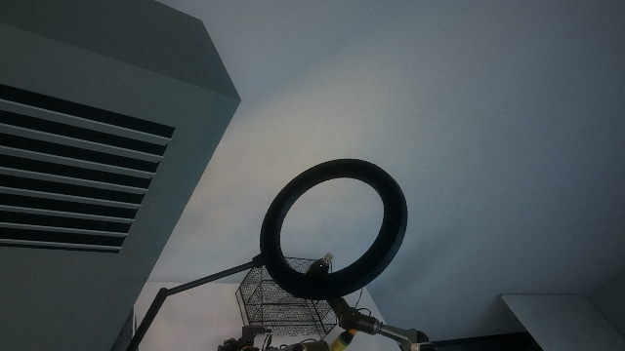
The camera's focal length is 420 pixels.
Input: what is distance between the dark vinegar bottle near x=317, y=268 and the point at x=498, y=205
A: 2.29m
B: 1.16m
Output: B: 1.16m
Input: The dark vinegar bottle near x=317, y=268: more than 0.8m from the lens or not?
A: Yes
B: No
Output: A: Yes
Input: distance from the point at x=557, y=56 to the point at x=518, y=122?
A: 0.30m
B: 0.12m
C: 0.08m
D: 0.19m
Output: A: 0.30m
